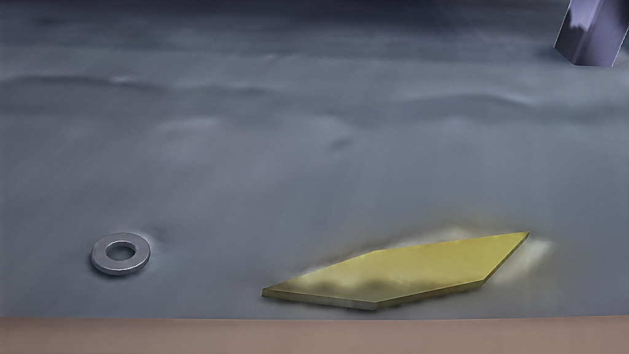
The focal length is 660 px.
Prompt: Is the yellow scrap @ x=441, y=260 located more distant from the camera compared to the spot at pixel x=295, y=118? Yes or no?
Response: No.

Prompt: For this image, determine the depth of the spot at pixel x=80, y=310. Tell me briefly.
Response: About 0.170 meters from the camera.

Prompt: Tell which is farther away: the spot at pixel x=223, y=326 or the small silver washer @ x=119, y=239. Answer in a sentence.
Response: The small silver washer @ x=119, y=239 is the farther one.

Prompt: What is the depth value of the spot at pixel x=88, y=22? Tell me briefly.
Response: 0.313 meters from the camera.

